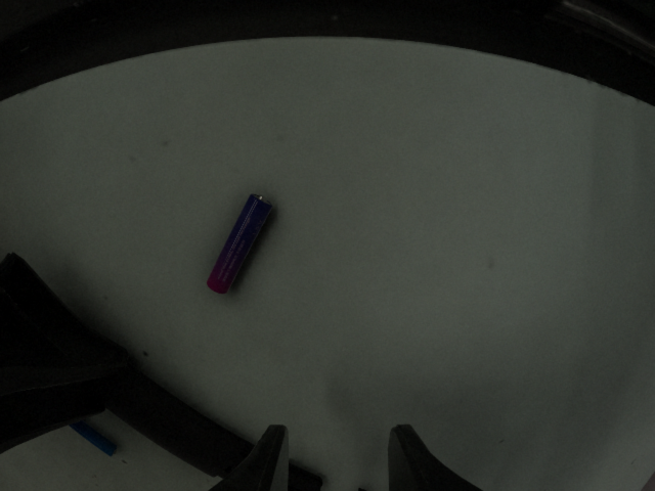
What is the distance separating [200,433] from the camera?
0.478ft

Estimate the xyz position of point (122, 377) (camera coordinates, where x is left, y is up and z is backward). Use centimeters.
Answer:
(10.5, -6.8, -13.9)

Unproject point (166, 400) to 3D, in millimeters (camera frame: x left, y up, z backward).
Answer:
(83, -80, -145)

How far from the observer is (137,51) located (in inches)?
5.22

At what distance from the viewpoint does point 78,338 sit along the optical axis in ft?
0.420

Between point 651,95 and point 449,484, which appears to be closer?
point 449,484

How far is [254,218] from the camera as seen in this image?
0.125 meters

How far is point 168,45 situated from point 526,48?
0.609 feet

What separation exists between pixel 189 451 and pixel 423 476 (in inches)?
5.43

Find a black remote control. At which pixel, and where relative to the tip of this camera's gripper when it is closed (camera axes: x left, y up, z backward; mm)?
[125, 397], offset (110, -2, -37)

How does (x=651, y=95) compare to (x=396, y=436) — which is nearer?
(x=396, y=436)

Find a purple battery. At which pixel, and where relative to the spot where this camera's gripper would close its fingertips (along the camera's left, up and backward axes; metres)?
(259, 207), offset (0.030, 0.092, -0.022)

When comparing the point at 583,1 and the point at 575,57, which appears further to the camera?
the point at 575,57

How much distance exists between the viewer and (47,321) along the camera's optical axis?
0.118 meters

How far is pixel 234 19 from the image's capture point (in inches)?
5.16

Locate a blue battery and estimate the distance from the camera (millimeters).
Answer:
[81, 425], 157 millimeters

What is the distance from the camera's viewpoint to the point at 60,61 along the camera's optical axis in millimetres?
130

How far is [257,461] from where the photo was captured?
7.7 cm

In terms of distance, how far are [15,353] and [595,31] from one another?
1.143ft

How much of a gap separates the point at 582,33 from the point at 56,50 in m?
0.316
